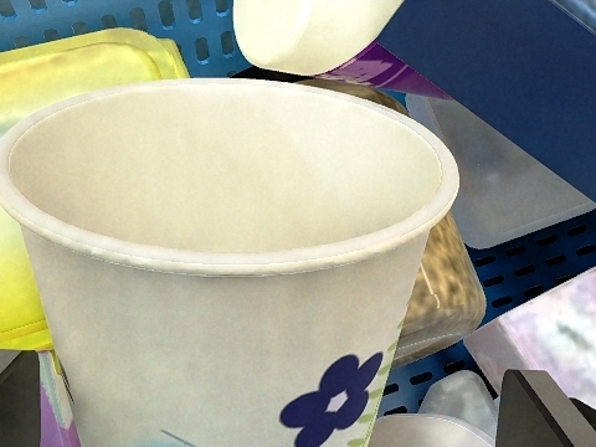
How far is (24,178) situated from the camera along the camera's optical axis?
0.133m

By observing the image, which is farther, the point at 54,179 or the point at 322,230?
the point at 322,230

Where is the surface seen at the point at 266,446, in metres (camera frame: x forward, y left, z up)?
(0.124, 0.005, -0.036)

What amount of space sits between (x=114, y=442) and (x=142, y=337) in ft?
0.092

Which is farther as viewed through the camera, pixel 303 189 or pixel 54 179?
pixel 303 189

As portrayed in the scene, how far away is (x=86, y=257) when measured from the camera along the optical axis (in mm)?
107

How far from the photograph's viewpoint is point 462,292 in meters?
0.195

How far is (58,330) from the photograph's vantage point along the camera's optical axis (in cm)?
12.4

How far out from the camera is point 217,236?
177 millimetres

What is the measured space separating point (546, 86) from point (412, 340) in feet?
0.224

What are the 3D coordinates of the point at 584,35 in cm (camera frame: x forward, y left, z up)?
(16.3, -6.1, 4.0)

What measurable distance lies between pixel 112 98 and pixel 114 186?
0.018 m

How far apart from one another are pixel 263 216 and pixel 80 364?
63mm

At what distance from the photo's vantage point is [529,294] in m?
0.266

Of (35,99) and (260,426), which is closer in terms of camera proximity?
(260,426)

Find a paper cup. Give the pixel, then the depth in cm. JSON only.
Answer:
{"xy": [189, 308], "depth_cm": 10.6}

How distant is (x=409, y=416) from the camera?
0.212 metres

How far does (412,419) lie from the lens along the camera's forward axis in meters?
0.209
